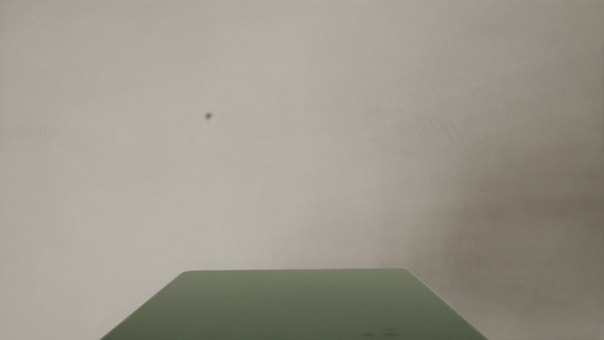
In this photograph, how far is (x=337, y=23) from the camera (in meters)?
0.190

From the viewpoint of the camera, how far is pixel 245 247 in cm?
17.2

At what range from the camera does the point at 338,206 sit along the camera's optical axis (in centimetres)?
17.2

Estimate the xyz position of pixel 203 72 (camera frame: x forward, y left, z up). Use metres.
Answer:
(0.191, 0.039, 0.038)

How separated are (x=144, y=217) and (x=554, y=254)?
144 mm

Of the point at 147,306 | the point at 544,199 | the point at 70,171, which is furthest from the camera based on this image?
the point at 70,171

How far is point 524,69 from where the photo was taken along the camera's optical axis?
17.7 centimetres

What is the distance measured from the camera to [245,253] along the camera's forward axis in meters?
0.171

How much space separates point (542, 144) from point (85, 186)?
169mm

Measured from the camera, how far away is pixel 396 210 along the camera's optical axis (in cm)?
17.0

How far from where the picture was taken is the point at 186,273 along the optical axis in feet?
0.307

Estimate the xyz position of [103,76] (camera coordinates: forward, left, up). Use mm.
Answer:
(195, 80, 38)

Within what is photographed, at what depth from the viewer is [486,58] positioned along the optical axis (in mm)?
180

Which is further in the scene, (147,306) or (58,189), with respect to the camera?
(58,189)

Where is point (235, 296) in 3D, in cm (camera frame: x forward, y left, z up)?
(7.6, 1.0, -2.0)

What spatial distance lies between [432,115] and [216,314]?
0.434ft

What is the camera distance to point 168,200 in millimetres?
179

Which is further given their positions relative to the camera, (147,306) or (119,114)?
(119,114)

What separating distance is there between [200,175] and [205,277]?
0.309ft

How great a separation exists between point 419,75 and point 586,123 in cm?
6.1

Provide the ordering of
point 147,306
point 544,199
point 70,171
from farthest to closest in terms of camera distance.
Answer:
point 70,171 > point 544,199 > point 147,306

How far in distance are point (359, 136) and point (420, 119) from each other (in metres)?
0.023

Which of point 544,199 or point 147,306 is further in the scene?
point 544,199
